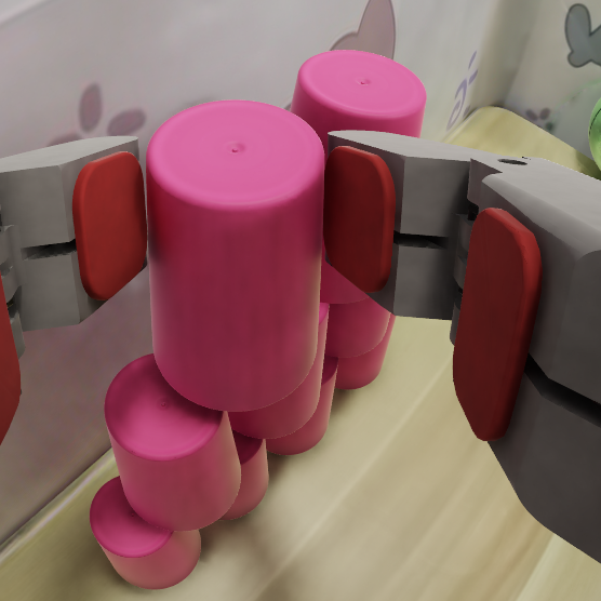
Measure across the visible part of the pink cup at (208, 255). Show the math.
Actual size ≈ 4.6 cm
Endpoints: (148, 255), (321, 255)
Size in the image = 321 − 148 = 173 px
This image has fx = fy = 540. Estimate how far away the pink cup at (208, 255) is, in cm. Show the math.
Depth = focal length × actual size / size in the image = 540 × 4.6 / 173 = 14.4 cm
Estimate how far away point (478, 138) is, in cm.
56.8
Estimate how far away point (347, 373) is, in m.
0.36
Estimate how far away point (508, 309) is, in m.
0.06
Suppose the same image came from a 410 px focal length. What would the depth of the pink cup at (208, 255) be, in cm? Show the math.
Depth = focal length × actual size / size in the image = 410 × 4.6 / 173 = 10.9 cm
